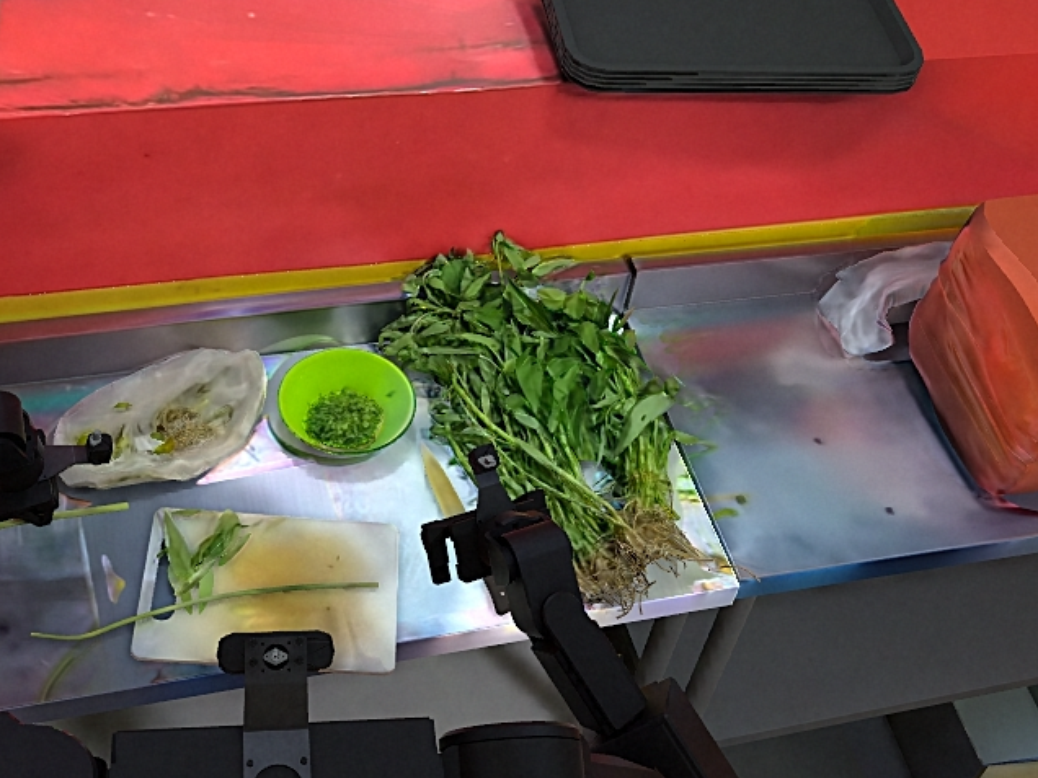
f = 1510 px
The lime green bowl is roughly 0.18 m across.
The lime green bowl lies at roughly 2.00 m from the camera.
